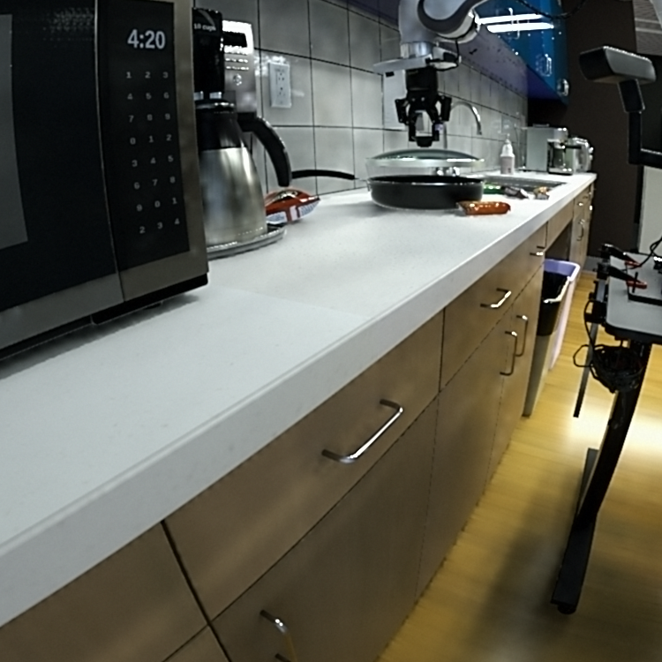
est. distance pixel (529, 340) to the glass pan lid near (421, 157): 69.5 cm
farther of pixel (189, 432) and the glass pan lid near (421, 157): the glass pan lid near (421, 157)
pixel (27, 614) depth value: 16.8 cm
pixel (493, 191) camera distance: 118.6 cm
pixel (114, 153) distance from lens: 30.2 cm
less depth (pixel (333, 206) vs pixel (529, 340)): pixel (333, 206)
